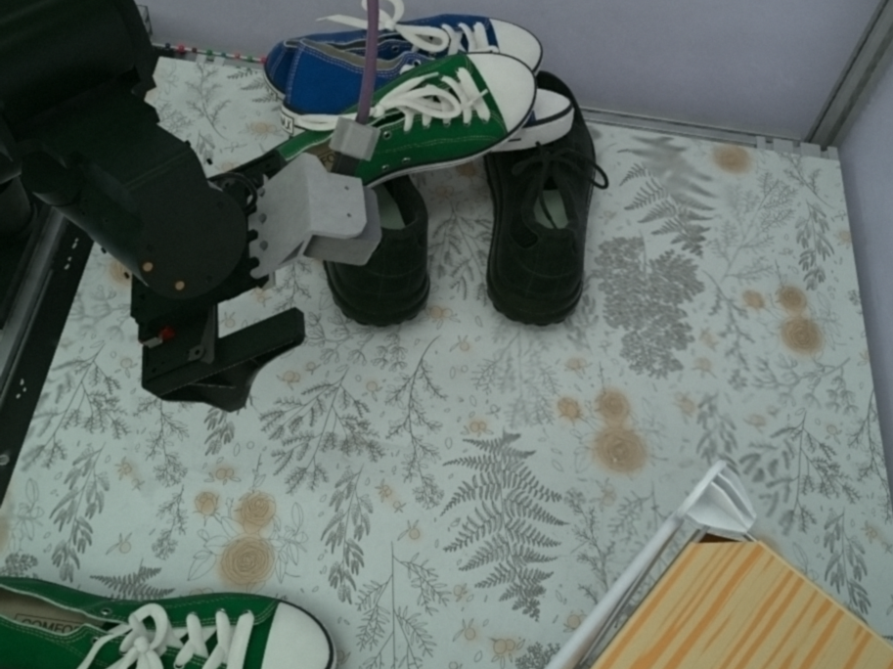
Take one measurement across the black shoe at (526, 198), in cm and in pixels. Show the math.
Real size ≈ 9.5 cm
Edge pixels: (491, 200), (591, 197)
Apparent size = √((591 − 491)² + (200 − 197)²) = 100 px
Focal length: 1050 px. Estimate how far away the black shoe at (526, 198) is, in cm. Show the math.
Distance from the camera = focal length × real size / apparent size = 1050 × 9.5 / 100 = 99.8 cm
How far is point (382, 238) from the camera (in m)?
0.836
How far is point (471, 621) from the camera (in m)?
0.787
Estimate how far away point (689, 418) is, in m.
0.906
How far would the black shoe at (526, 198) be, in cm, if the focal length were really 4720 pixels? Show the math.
Distance from the camera = focal length × real size / apparent size = 4720 × 9.5 / 100 = 448.4 cm
